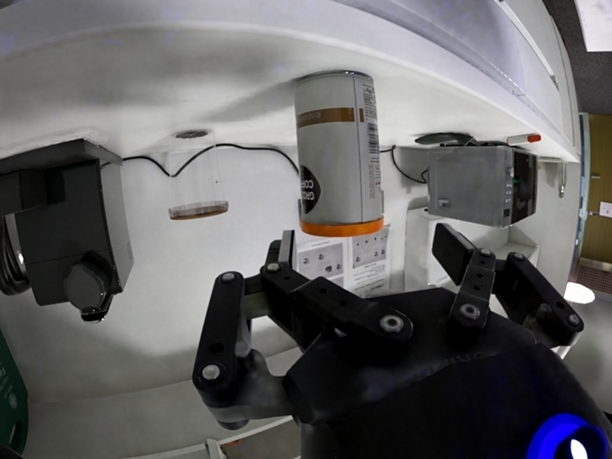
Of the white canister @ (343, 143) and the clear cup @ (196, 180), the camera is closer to the white canister.
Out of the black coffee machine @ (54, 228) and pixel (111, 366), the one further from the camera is pixel (111, 366).
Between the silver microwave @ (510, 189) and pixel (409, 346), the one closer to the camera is pixel (409, 346).
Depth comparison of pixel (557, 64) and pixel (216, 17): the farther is pixel (557, 64).
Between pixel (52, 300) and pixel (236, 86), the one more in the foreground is pixel (236, 86).
